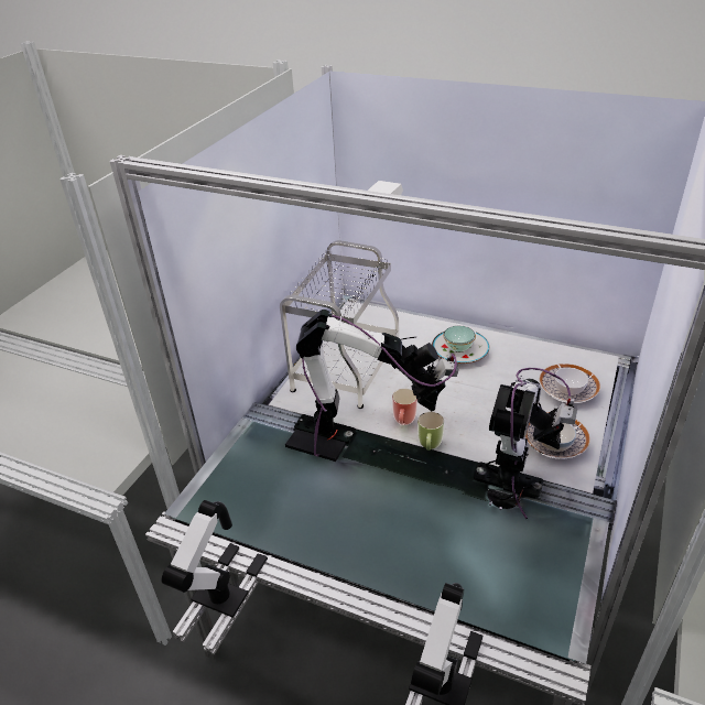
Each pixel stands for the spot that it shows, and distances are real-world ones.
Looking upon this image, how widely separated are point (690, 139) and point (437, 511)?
4.402 feet

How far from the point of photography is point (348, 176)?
257.7 centimetres

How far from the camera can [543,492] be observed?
2.010m

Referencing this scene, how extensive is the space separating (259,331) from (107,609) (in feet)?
4.191

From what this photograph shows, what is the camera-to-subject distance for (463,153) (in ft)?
7.658

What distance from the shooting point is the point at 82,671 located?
2.411 metres

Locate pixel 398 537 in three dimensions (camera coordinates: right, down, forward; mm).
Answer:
(129, 519, 1893)

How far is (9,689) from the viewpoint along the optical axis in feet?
7.782

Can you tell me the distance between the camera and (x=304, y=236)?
2460 mm

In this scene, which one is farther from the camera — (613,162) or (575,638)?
(613,162)

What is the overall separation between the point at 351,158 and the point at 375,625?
1640 millimetres

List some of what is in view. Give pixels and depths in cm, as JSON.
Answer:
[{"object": "silver metal dish rack", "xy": [370, 263], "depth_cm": 241.0}, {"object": "green mug", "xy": [430, 433], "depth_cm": 209.8}, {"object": "pink mug", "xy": [407, 407], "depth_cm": 218.4}]

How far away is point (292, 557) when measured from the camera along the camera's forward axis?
72.90 inches

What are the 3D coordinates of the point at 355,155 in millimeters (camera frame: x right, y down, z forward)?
(10, -735, 2513)

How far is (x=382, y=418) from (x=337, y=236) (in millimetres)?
846

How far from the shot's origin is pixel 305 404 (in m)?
2.355

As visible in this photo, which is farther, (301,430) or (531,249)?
(531,249)

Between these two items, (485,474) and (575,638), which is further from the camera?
(485,474)
